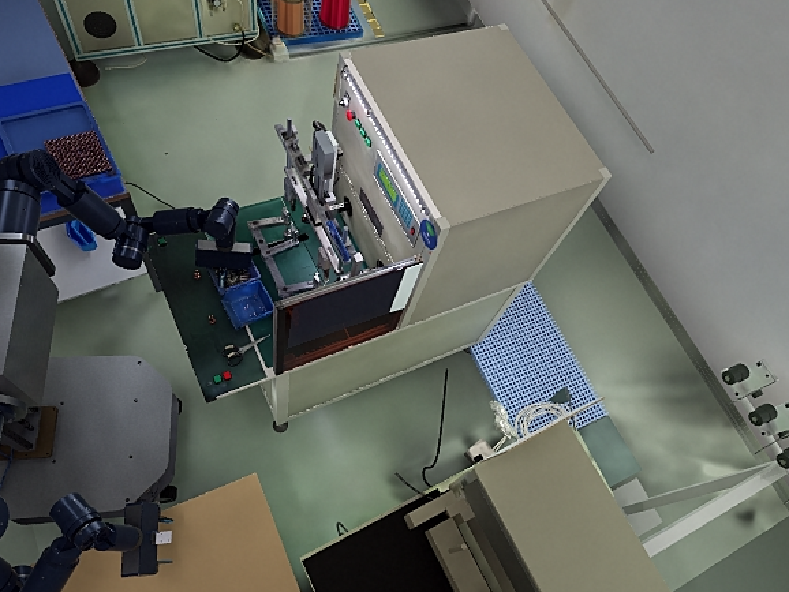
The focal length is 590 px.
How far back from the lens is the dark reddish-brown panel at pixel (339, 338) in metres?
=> 1.82 m
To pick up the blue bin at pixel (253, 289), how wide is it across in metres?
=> 0.14 m
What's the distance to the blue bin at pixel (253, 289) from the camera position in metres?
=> 1.92 m
